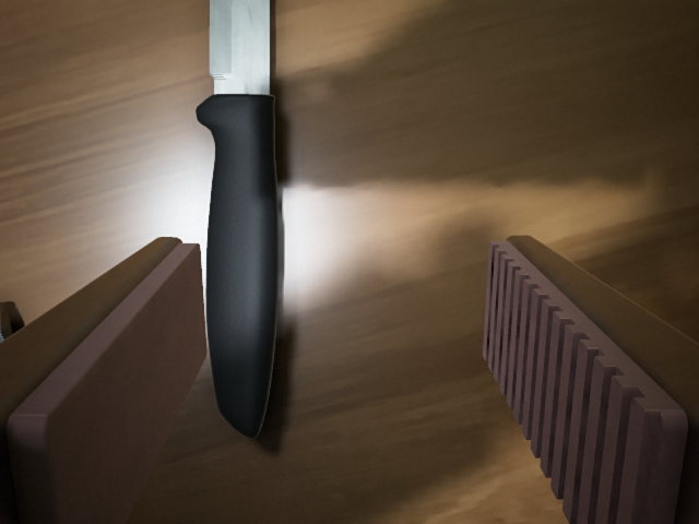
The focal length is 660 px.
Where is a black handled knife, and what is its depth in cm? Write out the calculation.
Location: (233, 265)
Opposite edges: (208, 219), (278, 217)
Size in pixels = sqrt((278 - 208)^2 + (219 - 217)^2) = 70 px
Actual size ≈ 2.2 cm
Depth = focal length * actual size / size in pixels = 660 * 2.2 / 70 = 20.7 cm
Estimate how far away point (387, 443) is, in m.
0.24
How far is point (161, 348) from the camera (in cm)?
8.1
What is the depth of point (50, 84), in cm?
21.0
